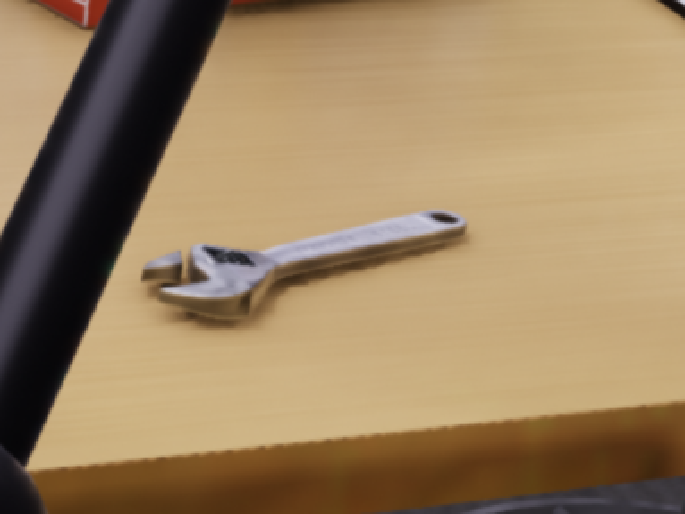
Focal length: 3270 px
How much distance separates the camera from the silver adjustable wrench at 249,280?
1079 millimetres
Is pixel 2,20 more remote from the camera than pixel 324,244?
yep
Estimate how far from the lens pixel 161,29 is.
512 millimetres
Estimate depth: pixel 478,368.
1068 millimetres
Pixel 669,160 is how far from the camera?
1281 millimetres
